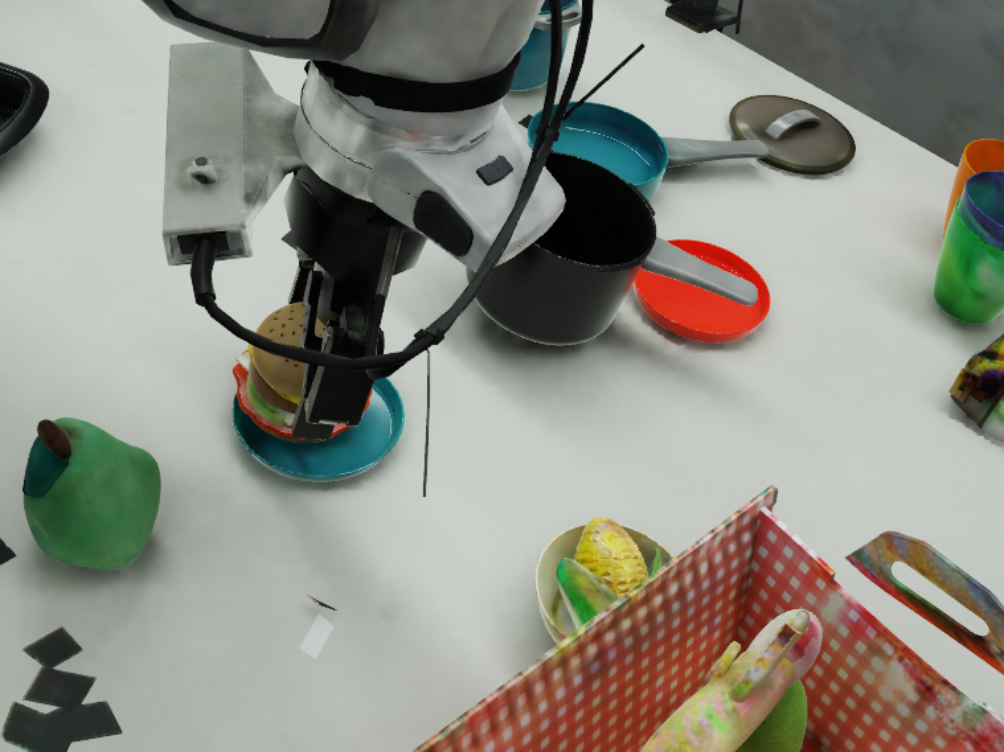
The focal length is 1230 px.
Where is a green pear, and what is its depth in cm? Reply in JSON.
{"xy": [83, 500], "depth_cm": 58.8}
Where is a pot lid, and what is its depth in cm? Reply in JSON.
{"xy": [824, 139], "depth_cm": 106.0}
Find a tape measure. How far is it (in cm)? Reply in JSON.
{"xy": [998, 389], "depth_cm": 81.7}
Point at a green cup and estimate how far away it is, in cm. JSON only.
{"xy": [980, 287], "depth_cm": 88.6}
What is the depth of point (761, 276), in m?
0.894
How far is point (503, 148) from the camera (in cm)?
56.8
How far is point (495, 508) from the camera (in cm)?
70.6
